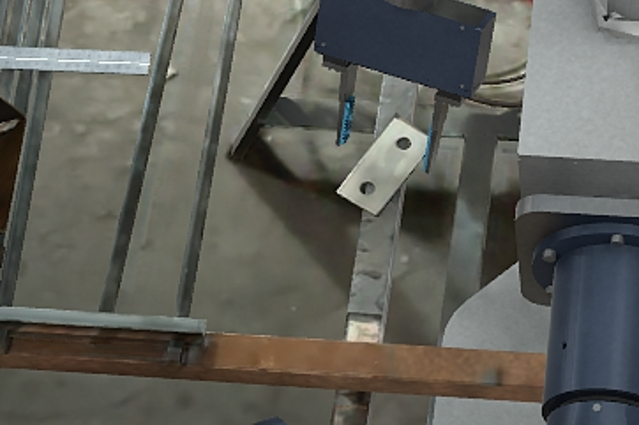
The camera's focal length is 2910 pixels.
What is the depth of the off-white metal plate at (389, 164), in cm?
296.8
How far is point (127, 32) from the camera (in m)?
3.899
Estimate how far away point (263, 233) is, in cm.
371.8
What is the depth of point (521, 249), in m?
2.319
